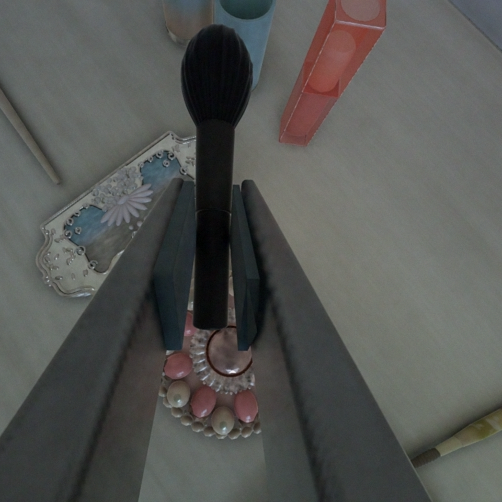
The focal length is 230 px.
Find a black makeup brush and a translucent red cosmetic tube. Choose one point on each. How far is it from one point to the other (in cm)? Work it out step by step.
Black makeup brush: pixel (221, 101), depth ≈ 7.9 cm
Translucent red cosmetic tube: pixel (308, 112), depth ≈ 13.3 cm
Difference in the image plane ≈ 5.7 cm
Depth difference = 13.3 - 7.9 = 5.4 cm
Straight-line distance = √(difference in the image plane² + depth difference²) = √(5.7² + 5.4²) = 7.9 cm
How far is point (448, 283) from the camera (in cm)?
15.2
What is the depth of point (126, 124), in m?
0.16
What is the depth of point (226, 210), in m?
0.08
